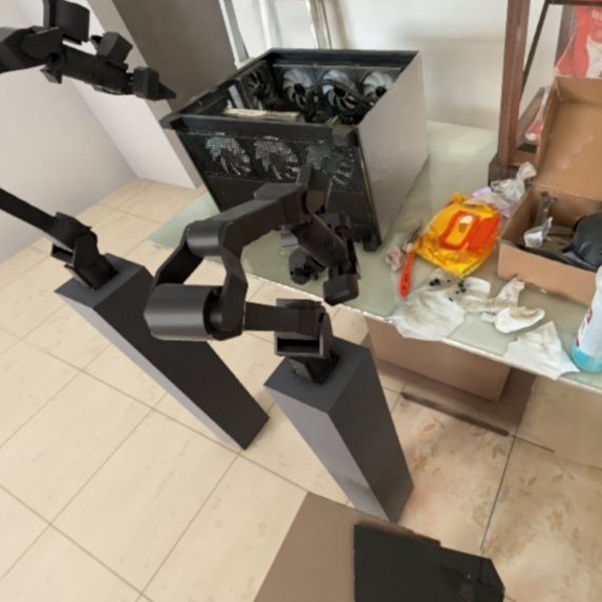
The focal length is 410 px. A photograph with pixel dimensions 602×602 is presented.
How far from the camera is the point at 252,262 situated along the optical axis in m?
1.024

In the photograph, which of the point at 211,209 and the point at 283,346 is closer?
the point at 283,346

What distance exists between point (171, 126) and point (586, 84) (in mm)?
832

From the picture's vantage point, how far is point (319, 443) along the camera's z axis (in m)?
0.900

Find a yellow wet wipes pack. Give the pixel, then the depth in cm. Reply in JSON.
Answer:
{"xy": [470, 227], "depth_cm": 82.6}

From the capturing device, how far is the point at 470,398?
4.629 feet

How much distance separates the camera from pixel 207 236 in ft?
1.574

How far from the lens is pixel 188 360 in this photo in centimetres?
131.4

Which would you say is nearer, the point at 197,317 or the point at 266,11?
the point at 197,317

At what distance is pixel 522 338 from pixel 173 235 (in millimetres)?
895

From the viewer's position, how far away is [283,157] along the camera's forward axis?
2.912 ft

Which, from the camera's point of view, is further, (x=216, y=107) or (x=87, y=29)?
(x=216, y=107)

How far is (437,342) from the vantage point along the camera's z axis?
1.309 metres

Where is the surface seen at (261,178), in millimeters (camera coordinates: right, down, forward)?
(-59, -272, 972)

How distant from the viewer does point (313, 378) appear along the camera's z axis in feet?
2.434

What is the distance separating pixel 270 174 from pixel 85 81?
381 millimetres

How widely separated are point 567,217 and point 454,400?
877mm

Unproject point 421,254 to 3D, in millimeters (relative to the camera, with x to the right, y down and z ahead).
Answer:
(274, -104, 859)
